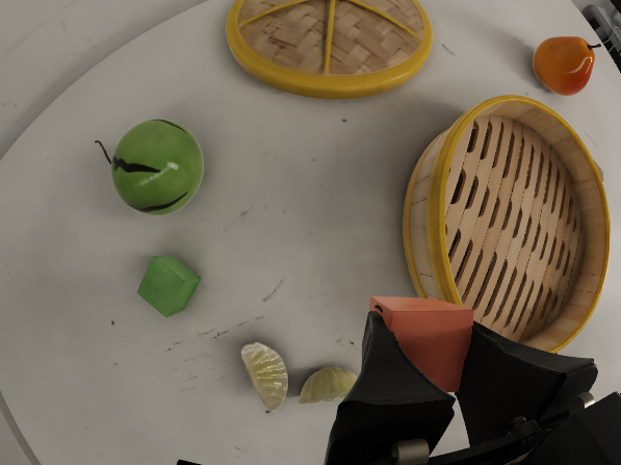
<question>What lateral correction lines the TCP up with the bamboo steamer located at [580, 299] in centimetres?</question>
<answer>22 right</answer>
<question>Work out how far left or right the orange toy pear is from the claw. Measure in centimetres.</question>
<answer>24 right</answer>
<question>Looking down the gripper's axis, how far ahead of the tips is the bamboo steamer located at [580, 299] in centimetres? Just the number.</question>
<answer>6</answer>
<question>how far do I still have to push forward to be even with the green cube located at [162, 273]
Measure in centimetres. Just the number.</question>
<answer>7</answer>
